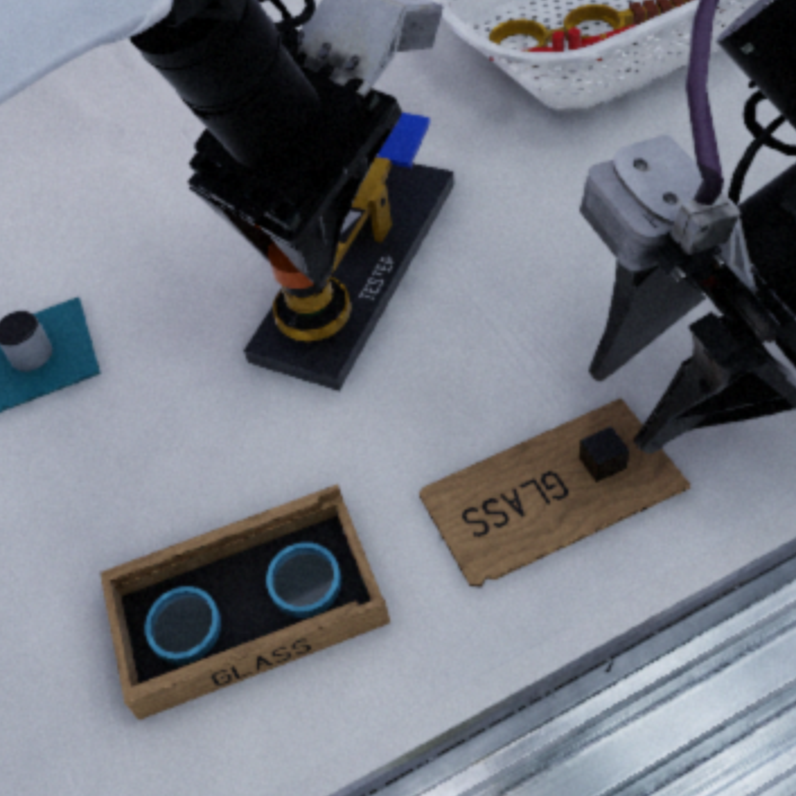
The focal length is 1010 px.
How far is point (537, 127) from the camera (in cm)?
77.7
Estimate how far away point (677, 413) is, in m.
0.48
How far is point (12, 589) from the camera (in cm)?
58.7
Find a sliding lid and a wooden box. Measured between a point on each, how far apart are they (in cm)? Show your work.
Sliding lid: at (600, 483), depth ≈ 56.4 cm
Wooden box: at (163, 686), depth ≈ 50.7 cm
Difference across the image ≈ 25.3 cm
Depth difference = 56.4 - 50.7 = 5.7 cm
Total distance = √(difference across the image² + depth difference²) = √(25.3² + 5.7²) = 25.9 cm
